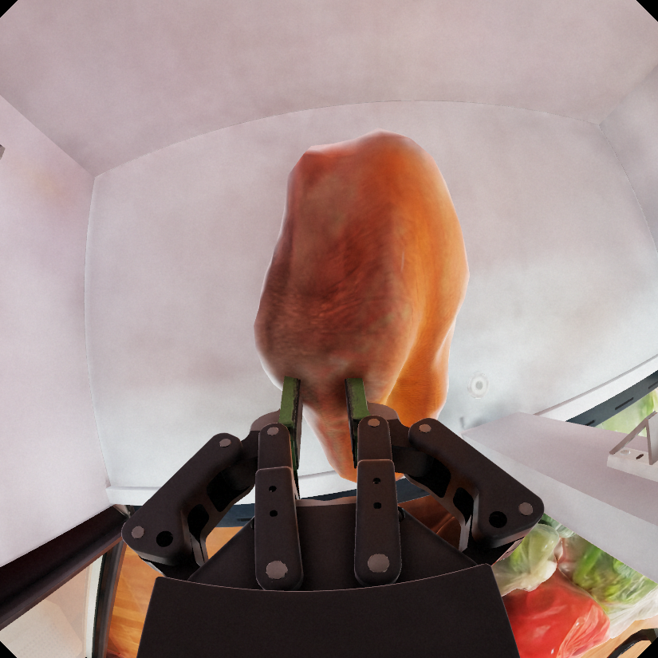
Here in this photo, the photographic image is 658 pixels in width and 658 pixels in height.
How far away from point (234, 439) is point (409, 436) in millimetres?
66

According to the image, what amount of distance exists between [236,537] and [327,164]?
0.542 feet

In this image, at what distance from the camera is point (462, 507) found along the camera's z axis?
9.3 cm

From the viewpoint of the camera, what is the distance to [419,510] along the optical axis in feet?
2.03

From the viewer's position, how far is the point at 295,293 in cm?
15.8

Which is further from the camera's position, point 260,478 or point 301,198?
point 301,198

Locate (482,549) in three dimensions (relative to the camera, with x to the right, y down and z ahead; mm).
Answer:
(46, 66, 69)

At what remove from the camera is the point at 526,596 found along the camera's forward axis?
0.36 m

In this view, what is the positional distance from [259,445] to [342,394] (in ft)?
0.17

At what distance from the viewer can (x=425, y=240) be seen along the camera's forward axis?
0.14m

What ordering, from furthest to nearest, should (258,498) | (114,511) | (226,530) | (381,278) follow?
1. (226,530)
2. (114,511)
3. (381,278)
4. (258,498)

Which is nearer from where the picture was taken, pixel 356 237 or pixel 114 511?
pixel 356 237

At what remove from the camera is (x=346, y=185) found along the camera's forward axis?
14.0 cm

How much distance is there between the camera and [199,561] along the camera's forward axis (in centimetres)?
7.5

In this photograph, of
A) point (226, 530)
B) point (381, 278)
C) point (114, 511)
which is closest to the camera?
point (381, 278)

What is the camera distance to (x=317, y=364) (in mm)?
143

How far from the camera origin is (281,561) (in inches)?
2.47

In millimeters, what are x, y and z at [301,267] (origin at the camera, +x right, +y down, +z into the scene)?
(-14, -31, 156)

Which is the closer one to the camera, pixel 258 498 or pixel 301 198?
pixel 258 498

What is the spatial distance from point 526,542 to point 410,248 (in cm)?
55.4

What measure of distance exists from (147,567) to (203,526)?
0.92 meters

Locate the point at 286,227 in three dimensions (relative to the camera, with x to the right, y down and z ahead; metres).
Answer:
(-0.023, -0.054, 0.160)

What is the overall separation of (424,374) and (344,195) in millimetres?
112
